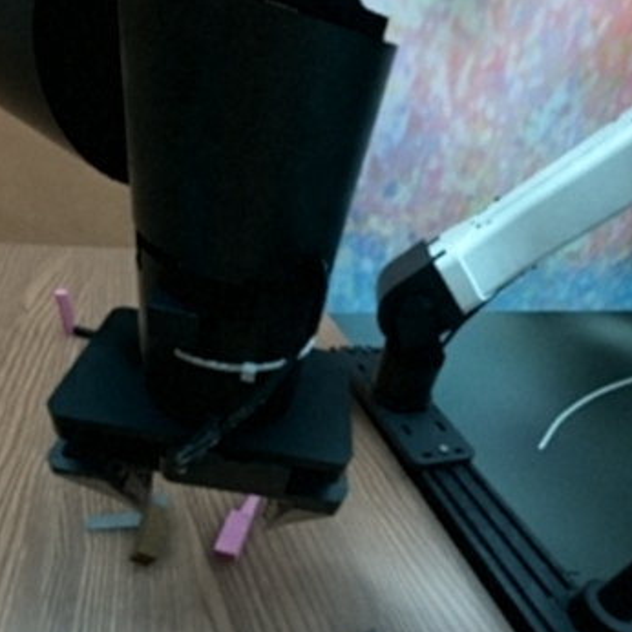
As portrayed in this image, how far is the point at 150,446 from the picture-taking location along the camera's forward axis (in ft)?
0.461

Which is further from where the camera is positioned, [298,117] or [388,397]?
[388,397]

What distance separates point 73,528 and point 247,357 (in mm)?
254

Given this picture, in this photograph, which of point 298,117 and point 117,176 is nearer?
point 298,117

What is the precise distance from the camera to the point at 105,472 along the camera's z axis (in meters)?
0.135

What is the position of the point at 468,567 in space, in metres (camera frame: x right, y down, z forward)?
(0.120, 0.201, 0.273)

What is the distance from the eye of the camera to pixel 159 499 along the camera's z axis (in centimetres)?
27.4

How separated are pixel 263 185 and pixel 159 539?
257mm

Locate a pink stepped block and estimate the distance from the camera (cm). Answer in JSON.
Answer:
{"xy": [240, 526], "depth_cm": 26.4}

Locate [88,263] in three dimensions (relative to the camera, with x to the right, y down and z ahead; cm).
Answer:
(-37.3, -6.1, 69.7)

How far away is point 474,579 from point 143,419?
0.281 m

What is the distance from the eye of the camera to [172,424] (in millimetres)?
127

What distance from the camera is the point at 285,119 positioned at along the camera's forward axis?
0.087m

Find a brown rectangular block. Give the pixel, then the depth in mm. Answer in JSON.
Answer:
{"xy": [158, 510], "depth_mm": 263}

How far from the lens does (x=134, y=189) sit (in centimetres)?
10.4

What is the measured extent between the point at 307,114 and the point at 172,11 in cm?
2.6

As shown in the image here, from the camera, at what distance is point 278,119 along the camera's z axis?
87 millimetres

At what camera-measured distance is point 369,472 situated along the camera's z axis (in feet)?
1.160
